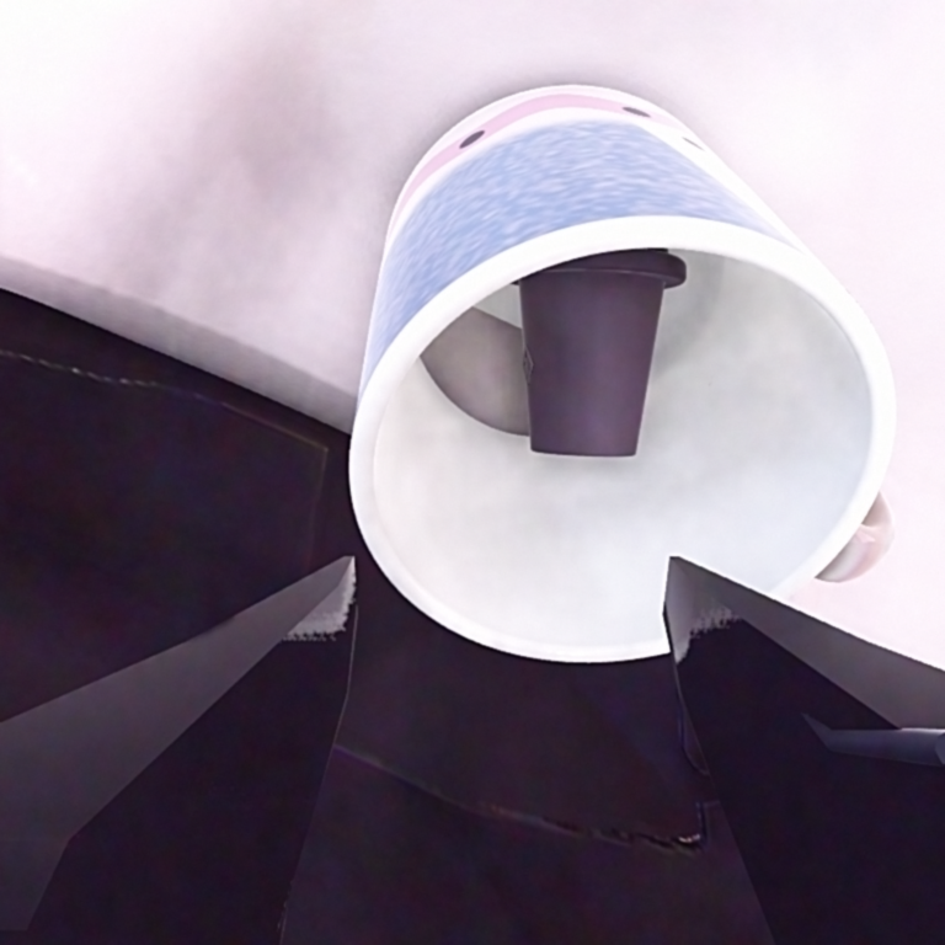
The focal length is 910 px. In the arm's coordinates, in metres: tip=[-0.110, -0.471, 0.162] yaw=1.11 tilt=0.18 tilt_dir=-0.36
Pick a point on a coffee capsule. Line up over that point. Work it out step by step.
Coffee capsule: pixel (567, 334)
Where the gripper would land: (489, 281)
Offset right in the image: about 0.014 m
Offset up in the image: about 0.006 m (as if seen from straight overhead; perspective puts the point's pixel below the landing spot)
Image right, in the arm's axes = (cos(yaw), sin(yaw)) = (cos(1.11), sin(1.11)) = (0.445, 0.896)
Image up, in the arm's axes = (-sin(yaw), cos(yaw)) = (-0.896, 0.445)
Move = offset right * image right + offset up * image up = 0.014 * (0.445, 0.896) + 0.006 * (-0.896, 0.445) = (0.001, 0.015) m
Target = tip + move = (-0.110, -0.471) + (0.001, 0.015) = (-0.109, -0.456) m
Distance to move = sqrt(0.001^2 + 0.015^2) = 0.015 m
Lined up before the move (within 0.02 m)? 0.015 < 0.02, so yes
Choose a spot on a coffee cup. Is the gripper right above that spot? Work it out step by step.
Coffee cup: pixel (575, 542)
Where the gripper would land: (489, 281)
Offset right in the image: about 0.017 m
Offset up in the image: about -0.034 m
Image right, in the arm's axes = (cos(yaw), sin(yaw)) = (cos(1.11), sin(1.11)) = (0.445, 0.896)
Image up, in the arm's axes = (-sin(yaw), cos(yaw)) = (-0.896, 0.445)
Move = offset right * image right + offset up * image up = 0.017 * (0.445, 0.896) + (-0.034) * (-0.896, 0.445) = (0.038, 0.000) m
Target = tip + move = (-0.110, -0.471) + (0.038, 0.000) = (-0.072, -0.471) m
Distance to move = sqrt(0.038^2 + 0.000^2) = 0.038 m
Lined up (within 0.02 m)? 0.038 >= 0.02, so no
